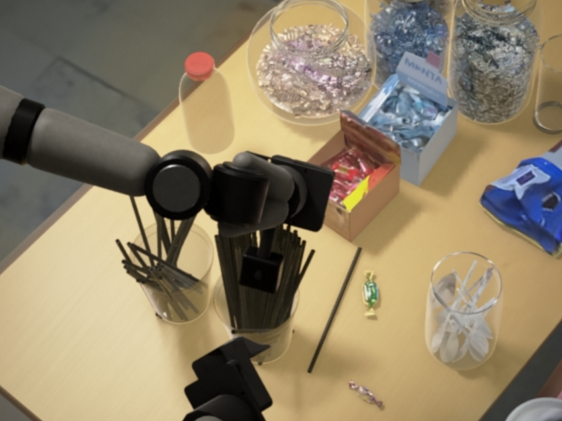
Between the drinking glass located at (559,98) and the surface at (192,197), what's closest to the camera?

The surface at (192,197).

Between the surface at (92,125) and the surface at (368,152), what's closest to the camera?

The surface at (92,125).

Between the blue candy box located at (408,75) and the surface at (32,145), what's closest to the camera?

The surface at (32,145).

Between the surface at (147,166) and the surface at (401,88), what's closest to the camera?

The surface at (147,166).

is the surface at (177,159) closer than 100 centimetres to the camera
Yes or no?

No.

